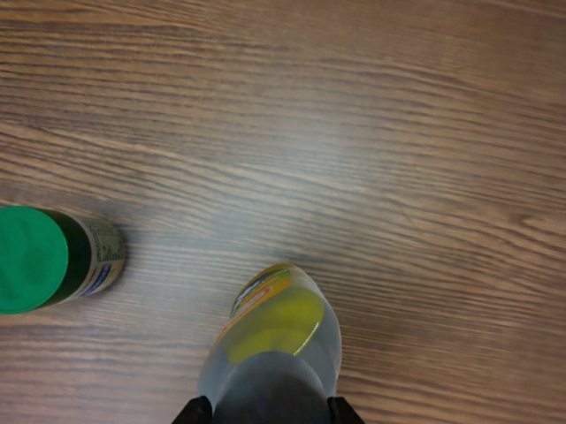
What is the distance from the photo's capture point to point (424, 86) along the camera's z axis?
0.310 m

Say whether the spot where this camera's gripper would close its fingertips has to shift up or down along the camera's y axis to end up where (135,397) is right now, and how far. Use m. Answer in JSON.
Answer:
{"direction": "down", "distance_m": 0.103}

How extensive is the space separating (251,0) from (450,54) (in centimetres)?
19.9

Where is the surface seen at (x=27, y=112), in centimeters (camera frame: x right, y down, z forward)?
(-23.2, -9.0, 29.4)

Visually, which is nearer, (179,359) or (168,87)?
(179,359)

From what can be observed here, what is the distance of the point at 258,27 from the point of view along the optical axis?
12.18 inches

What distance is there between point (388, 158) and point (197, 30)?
0.713 ft

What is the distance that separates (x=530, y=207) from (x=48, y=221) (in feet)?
1.285

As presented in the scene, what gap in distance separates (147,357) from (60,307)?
8.6 cm

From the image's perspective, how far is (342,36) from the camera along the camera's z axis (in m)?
0.311

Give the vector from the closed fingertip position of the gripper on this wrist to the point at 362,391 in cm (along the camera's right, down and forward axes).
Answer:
(7.2, 10.2, 19.5)

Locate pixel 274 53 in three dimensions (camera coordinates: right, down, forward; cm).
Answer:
(-0.8, -15.1, 30.8)

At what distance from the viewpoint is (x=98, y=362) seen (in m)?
0.277

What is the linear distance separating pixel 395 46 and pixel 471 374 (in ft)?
1.021

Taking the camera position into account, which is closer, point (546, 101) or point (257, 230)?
point (257, 230)

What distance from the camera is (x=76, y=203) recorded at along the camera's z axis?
0.946ft

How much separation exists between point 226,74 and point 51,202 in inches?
7.70

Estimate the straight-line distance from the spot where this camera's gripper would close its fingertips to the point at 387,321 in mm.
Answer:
227

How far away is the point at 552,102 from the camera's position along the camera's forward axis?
0.313 metres

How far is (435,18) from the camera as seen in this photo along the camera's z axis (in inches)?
12.46

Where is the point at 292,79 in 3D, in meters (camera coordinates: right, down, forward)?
(0.009, -0.125, 0.306)

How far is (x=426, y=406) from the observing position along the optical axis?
28.3 cm

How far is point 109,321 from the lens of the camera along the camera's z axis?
0.919 feet

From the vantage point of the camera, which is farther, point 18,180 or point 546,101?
point 546,101

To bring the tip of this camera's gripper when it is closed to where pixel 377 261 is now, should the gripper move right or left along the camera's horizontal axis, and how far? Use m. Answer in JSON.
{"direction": "right", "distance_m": 0.088}
